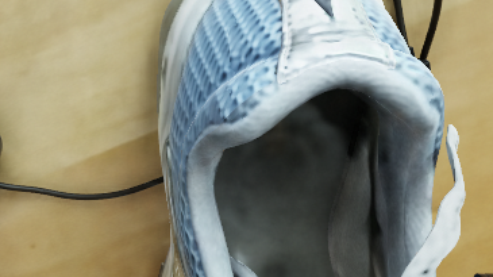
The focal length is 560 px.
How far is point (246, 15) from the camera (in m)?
0.142
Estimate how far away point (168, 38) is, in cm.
19.2
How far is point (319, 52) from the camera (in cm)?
12.0
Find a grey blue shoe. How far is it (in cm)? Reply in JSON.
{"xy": [324, 95], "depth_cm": 19.6}
